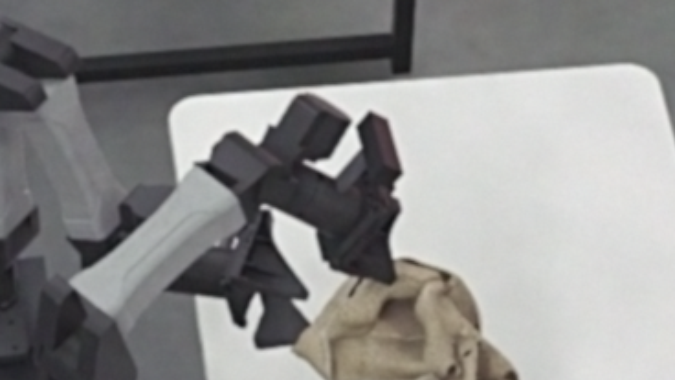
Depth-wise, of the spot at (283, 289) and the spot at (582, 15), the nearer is the spot at (283, 289).
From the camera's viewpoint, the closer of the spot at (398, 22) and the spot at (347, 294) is the spot at (347, 294).
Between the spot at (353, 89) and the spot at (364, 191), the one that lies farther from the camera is the spot at (353, 89).
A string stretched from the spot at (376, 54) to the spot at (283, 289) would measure 6 feet.
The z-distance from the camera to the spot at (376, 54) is 20 feet.
